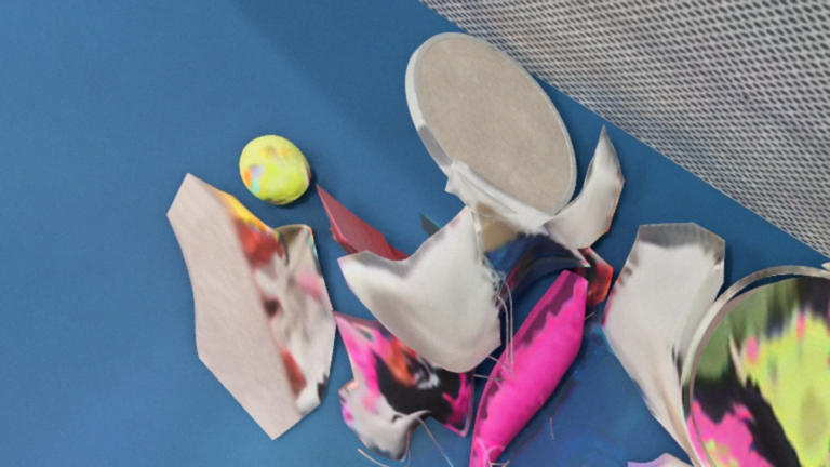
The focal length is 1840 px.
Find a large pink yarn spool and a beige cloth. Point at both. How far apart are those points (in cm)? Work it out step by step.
Large pink yarn spool: pixel (498, 422), depth ≈ 165.5 cm
Beige cloth: pixel (238, 294), depth ≈ 168.2 cm
Gap in the image plane ≈ 26.3 cm
Depth gap = 168.2 - 165.5 = 2.7 cm
Total distance = sqrt(gap in the image plane^2 + depth gap^2) = sqrt(26.3^2 + 2.7^2) = 26.4 cm
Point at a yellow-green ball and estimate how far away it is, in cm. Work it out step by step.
Position in the image: (265, 172)
Edge pixels: (248, 143), (299, 195)
Size in pixels = sqrt((299 - 248)^2 + (195 - 143)^2) = 73 px
Physical size ≈ 6.9 cm
Depth = focal length * physical size / size in pixels = 1840 * 6.9 / 73 = 173.9 cm
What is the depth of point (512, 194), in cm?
162.4
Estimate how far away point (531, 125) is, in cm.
169.7
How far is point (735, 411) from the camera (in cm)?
162.8
